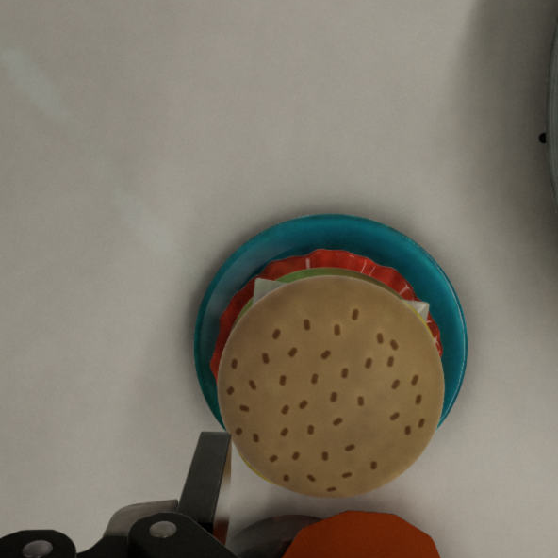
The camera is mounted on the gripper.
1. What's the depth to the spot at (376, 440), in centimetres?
approximately 19.2 centimetres
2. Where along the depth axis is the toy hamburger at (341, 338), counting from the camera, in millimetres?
approximately 188 millimetres
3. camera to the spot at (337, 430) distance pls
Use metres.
approximately 0.191 metres
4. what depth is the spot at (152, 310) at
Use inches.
approximately 10.2 inches
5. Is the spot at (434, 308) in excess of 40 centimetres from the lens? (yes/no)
no
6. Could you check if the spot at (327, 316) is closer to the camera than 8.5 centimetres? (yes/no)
no
